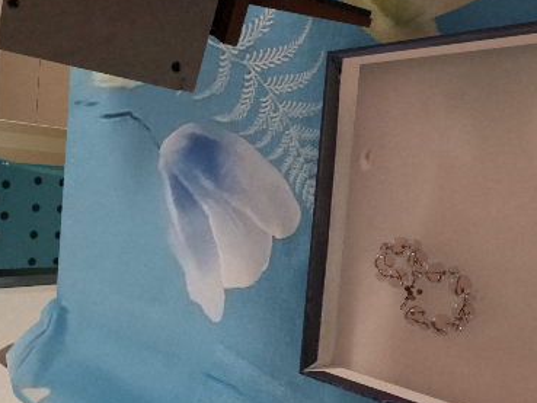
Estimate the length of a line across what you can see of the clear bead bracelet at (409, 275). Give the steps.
True size ≈ 5.8 cm
Edges: (380, 250), (465, 324)
Size in pixels = √((465 − 380)² + (324 − 250)²) = 113 px
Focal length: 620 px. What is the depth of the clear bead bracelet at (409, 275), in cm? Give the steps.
Depth = focal length × true size ÷ size in pixels = 620 × 5.8 ÷ 113 = 31.8 cm
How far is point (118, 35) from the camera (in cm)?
25.3
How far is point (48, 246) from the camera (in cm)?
116.1
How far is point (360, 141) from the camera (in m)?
0.37
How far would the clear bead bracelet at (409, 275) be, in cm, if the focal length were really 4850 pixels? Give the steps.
Depth = focal length × true size ÷ size in pixels = 4850 × 5.8 ÷ 113 = 248.9 cm
